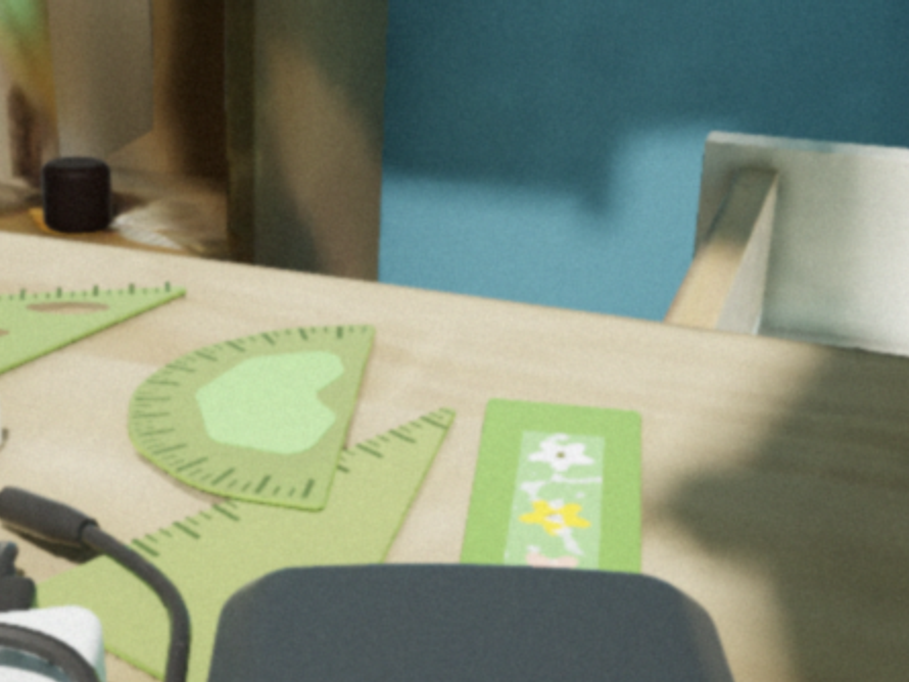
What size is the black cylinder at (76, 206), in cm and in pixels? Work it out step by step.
Physical size ≈ 8.1 cm
Edge pixels: (76, 157), (76, 234)
Apparent size = 234 - 157 = 77 px
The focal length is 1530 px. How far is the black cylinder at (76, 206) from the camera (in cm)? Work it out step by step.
Distance = focal length × physical size / apparent size = 1530 × 8.1 / 77 = 160.9 cm
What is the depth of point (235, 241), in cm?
145.8
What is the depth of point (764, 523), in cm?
29.6
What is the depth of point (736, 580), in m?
0.28
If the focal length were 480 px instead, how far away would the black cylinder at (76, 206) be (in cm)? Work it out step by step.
Distance = focal length × physical size / apparent size = 480 × 8.1 / 77 = 50.5 cm
